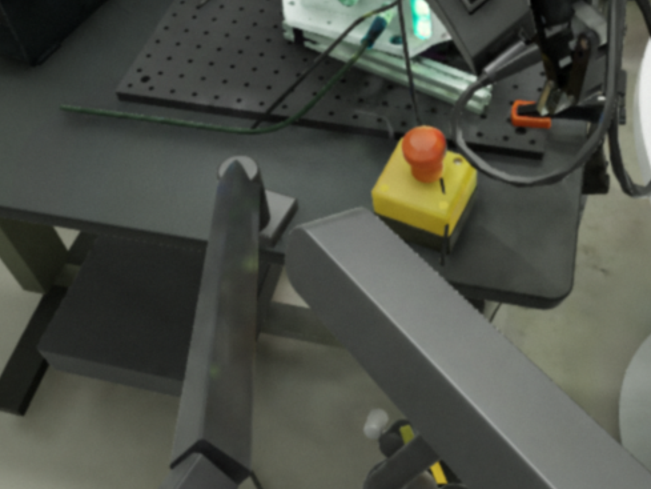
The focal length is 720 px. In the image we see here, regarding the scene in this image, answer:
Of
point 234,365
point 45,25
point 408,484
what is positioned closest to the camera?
point 408,484

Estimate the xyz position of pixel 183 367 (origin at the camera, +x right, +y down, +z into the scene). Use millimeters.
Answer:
(-246, 211, 1248)

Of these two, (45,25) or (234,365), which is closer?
(234,365)

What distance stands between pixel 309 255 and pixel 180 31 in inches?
25.73

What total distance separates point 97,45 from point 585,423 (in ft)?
2.579

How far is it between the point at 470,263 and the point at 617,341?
0.904m

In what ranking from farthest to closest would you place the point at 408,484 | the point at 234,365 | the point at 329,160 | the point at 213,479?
1. the point at 329,160
2. the point at 234,365
3. the point at 213,479
4. the point at 408,484

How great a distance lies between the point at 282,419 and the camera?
136.1 cm

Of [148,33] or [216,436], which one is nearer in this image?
[216,436]

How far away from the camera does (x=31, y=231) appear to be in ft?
4.541

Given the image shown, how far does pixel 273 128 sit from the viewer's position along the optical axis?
28.34 inches

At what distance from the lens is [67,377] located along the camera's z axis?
1.447 m

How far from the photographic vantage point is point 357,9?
74.9 centimetres

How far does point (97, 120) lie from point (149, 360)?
58.9 centimetres

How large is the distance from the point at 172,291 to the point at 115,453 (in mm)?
320

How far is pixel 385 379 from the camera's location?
24.4 cm

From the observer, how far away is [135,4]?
902 mm

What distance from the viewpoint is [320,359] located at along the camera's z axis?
143.0 centimetres

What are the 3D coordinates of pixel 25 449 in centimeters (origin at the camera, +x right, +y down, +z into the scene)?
(-56.2, 38.5, 136.3)

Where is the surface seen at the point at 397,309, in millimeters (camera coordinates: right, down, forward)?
(24, 21, 236)

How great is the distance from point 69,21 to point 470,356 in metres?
0.789

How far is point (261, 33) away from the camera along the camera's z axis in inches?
32.65

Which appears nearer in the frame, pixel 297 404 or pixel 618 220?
pixel 297 404
